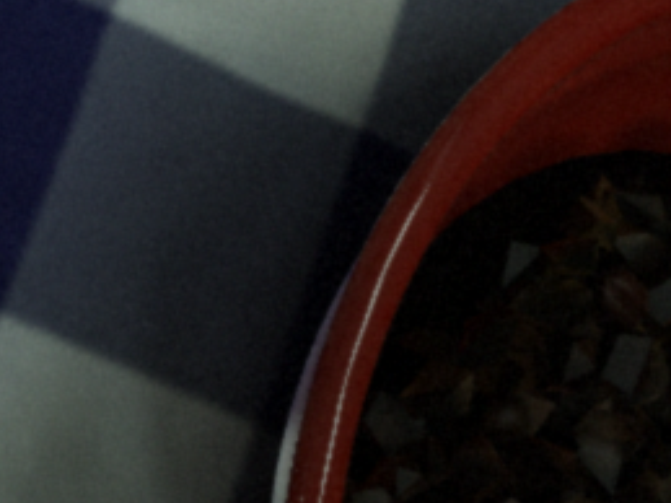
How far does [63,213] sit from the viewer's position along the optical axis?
0.283 meters

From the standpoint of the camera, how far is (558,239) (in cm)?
30.6

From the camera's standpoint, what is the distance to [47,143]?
282 millimetres

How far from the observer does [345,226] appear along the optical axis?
304 millimetres

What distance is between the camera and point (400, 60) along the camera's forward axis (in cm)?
30.8

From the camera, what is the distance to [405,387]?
0.963 feet

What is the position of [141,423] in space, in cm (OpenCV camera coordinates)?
(-2.6, 2.3, 28.8)

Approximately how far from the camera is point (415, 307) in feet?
0.966

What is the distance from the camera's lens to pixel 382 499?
27.5 cm

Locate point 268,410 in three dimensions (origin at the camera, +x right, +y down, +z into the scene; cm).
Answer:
(-0.9, 2.2, 29.7)

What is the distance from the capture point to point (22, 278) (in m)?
0.280

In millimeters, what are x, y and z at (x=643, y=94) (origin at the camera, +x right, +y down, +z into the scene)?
(43, -22, 302)
